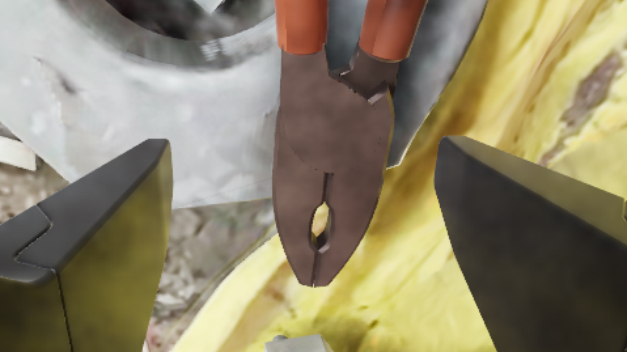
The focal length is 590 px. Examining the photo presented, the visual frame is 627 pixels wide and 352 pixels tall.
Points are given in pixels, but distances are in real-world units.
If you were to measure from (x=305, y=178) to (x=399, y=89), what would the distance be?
3.6 cm

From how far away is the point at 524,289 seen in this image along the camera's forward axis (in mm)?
85

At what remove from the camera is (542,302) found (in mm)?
81

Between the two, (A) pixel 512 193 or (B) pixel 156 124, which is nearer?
(A) pixel 512 193

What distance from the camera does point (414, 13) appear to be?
14.0cm

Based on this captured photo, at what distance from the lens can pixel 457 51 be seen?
0.165 metres

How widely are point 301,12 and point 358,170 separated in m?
0.047

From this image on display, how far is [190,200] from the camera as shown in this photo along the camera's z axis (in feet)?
0.600

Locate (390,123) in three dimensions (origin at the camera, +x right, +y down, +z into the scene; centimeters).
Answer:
(2.0, -1.4, 15.7)

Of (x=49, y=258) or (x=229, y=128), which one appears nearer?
(x=49, y=258)

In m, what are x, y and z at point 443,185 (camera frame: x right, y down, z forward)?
(0.023, 0.002, 0.109)

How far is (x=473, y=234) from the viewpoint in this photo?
3.82 inches

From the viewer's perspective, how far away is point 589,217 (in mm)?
73

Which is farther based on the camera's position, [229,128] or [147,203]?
[229,128]

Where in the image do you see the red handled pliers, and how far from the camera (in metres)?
[313, 110], 0.153 metres

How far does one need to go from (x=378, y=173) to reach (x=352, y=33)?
38 mm

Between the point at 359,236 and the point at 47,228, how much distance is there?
117 mm

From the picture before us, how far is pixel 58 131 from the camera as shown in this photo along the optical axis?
0.552 ft
